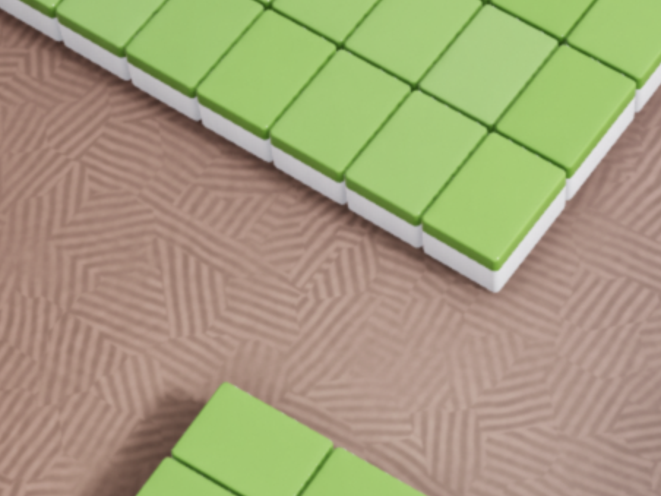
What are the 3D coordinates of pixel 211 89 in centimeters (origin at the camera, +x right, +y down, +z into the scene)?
(-4.8, -6.3, 97.9)

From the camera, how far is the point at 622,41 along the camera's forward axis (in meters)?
0.978

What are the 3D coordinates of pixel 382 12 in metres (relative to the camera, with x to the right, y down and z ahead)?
(0.021, -0.095, 0.993)

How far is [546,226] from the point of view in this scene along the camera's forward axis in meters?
0.959

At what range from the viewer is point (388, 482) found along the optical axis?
883 millimetres

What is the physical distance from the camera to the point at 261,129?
96.8cm

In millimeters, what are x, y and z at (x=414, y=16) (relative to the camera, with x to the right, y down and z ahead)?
(34, -93, 991)

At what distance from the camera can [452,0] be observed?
99.4 centimetres

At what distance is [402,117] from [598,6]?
0.095 meters

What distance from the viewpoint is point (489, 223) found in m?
0.938

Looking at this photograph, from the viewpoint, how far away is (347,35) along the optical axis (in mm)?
990

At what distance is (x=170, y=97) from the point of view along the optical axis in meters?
0.999

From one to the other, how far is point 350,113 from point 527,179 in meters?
0.076

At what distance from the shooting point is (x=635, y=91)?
0.970 m

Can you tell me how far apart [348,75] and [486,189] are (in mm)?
77
